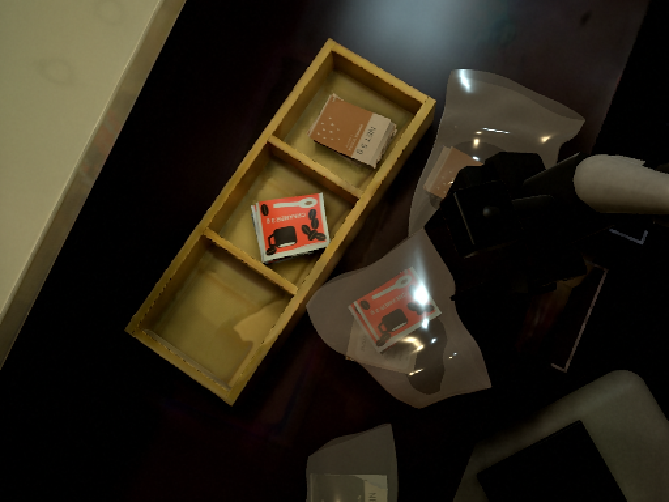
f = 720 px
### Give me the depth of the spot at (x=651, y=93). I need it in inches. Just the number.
59.5

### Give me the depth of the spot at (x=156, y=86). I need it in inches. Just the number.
29.3

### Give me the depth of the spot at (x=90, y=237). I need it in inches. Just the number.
28.3

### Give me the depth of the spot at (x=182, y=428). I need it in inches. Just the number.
26.7

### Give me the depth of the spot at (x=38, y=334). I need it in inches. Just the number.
27.7

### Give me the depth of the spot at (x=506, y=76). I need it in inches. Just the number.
28.4

